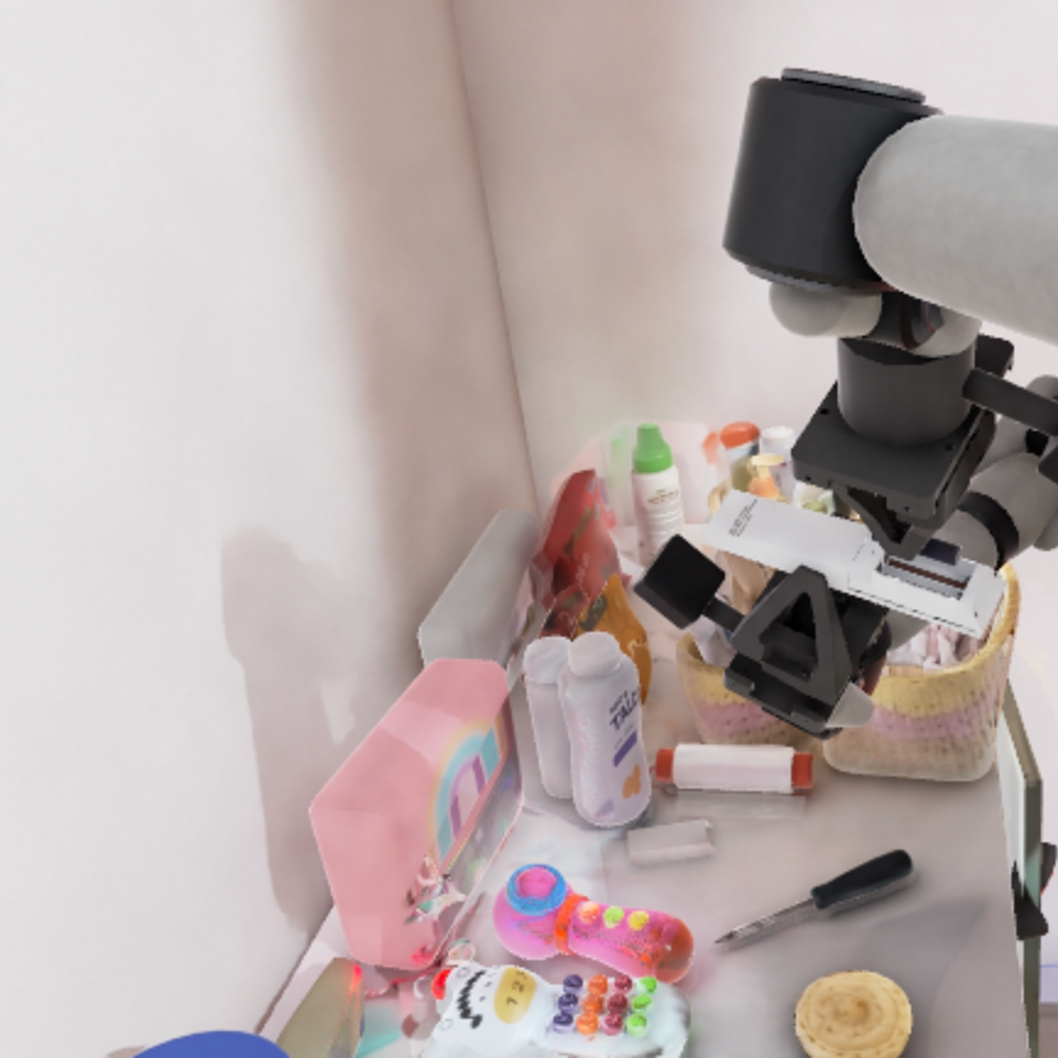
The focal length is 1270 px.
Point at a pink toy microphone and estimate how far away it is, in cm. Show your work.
Pixel: (540, 895)
Endpoints: (497, 895), (686, 972)
Apparent size = sqrt((686 - 497)**2 + (972 - 895)**2) = 204 px
Real size ~ 14.5 cm
Distance from the camera = focal length * real size / apparent size = 1270 * 14.5 / 204 = 90.3 cm
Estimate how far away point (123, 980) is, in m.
0.761
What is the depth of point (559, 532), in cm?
126.9
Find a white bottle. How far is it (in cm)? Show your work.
Pixel: (618, 760)
Endpoints: (570, 745), (641, 737)
Apparent size = sqrt((641 - 570)**2 + (745 - 737)**2) = 71 px
Real size ~ 5.7 cm
Distance from the camera = focal length * real size / apparent size = 1270 * 5.7 / 71 = 102.0 cm
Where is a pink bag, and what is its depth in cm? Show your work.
Pixel: (402, 848)
Endpoints: (343, 932), (499, 664)
Apparent size = sqrt((499 - 343)**2 + (932 - 664)**2) = 310 px
Real size ~ 22.9 cm
Distance from the camera = focal length * real size / apparent size = 1270 * 22.9 / 310 = 93.8 cm
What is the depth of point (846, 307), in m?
0.414
